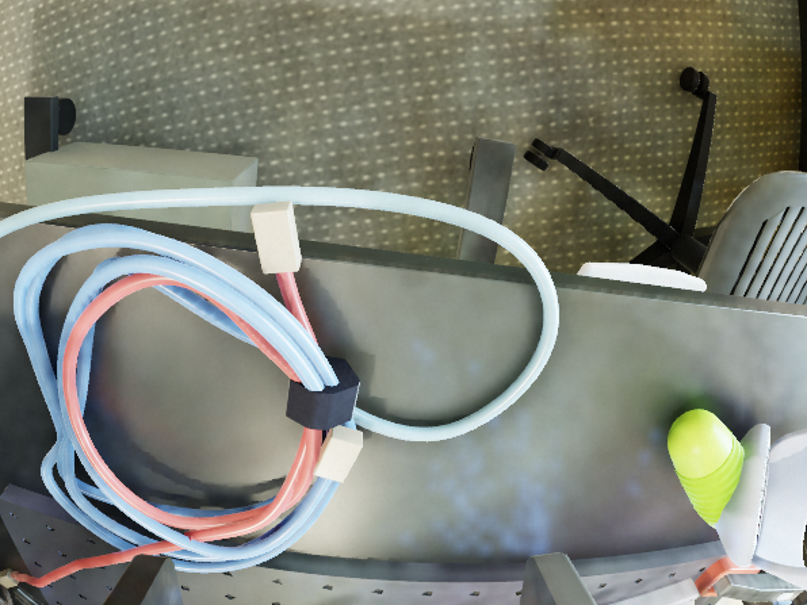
what in-plane offset gets the end effector aligned with the surface at (490, 379) in the wrist cam view
(in inches) Reply in plain English.
Answer:
2.0 inches to the right and 0.2 inches up in the end effector's frame.
what in-plane offset gets the end effector aligned with the surface at (79, 233) in the wrist cam view
(in inches) Reply in plain English.
Answer:
3.6 inches to the left and 2.4 inches up in the end effector's frame.
Depth reading at the white green handheld gadget at pixel (750, 491), in inches? Tell me briefly.
Answer:
About 6.2 inches.
